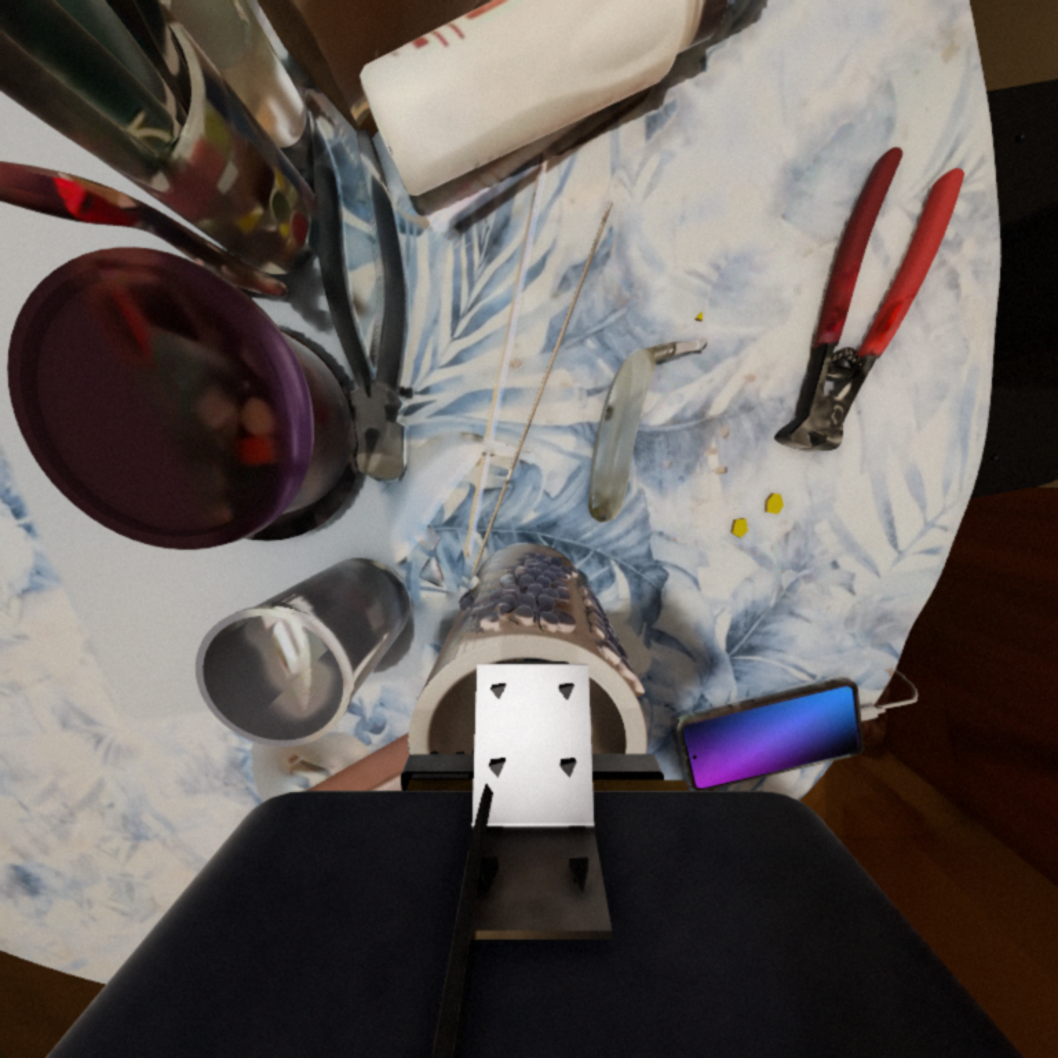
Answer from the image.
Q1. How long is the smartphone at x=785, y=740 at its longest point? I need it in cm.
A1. My estimate is 16 centimetres.

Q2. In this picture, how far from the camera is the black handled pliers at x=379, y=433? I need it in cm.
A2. Roughly 25 centimetres.

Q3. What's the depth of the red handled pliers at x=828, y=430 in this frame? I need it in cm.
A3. Roughly 25 centimetres from the viewpoint.

